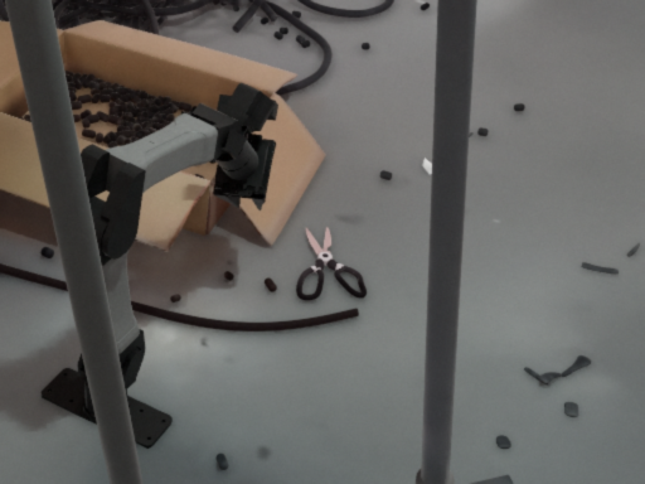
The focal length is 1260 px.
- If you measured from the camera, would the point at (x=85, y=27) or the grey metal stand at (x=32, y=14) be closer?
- Pretty sure it's the grey metal stand at (x=32, y=14).
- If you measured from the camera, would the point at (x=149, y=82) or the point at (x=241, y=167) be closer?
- Pretty sure it's the point at (x=241, y=167).
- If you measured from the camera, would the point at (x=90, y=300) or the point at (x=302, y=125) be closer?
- Pretty sure it's the point at (x=90, y=300).
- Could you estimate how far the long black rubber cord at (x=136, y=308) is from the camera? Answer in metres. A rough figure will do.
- It's about 2.1 meters away.
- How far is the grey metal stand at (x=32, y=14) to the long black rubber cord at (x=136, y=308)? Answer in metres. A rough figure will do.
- Estimated: 1.1 meters.
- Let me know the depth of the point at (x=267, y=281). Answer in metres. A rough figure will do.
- Approximately 2.2 meters.
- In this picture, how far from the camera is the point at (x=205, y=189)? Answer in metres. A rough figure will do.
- 2.2 meters from the camera.
